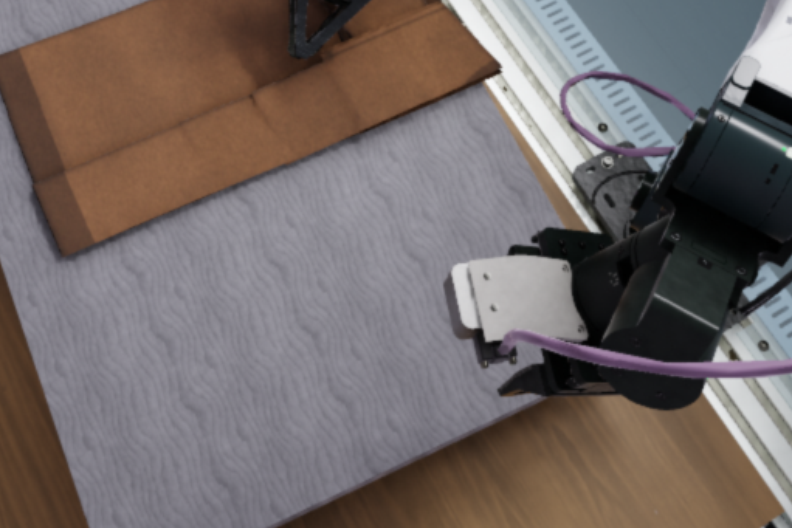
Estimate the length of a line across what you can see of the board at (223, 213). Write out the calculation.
Actual span ~ 44.0 cm
Endpoints: (8, 285), (503, 120)
Span in the image = sqrt((503 - 8)**2 + (285 - 120)**2) = 522 px
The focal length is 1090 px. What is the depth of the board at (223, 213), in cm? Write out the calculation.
Depth = focal length * actual span / span in the image = 1090 * 44.0 / 522 = 91.9 cm
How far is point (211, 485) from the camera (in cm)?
82.1
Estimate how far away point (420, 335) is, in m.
0.883
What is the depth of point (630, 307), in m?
0.573
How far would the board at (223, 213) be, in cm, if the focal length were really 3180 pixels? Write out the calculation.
Depth = focal length * actual span / span in the image = 3180 * 44.0 / 522 = 268.0 cm
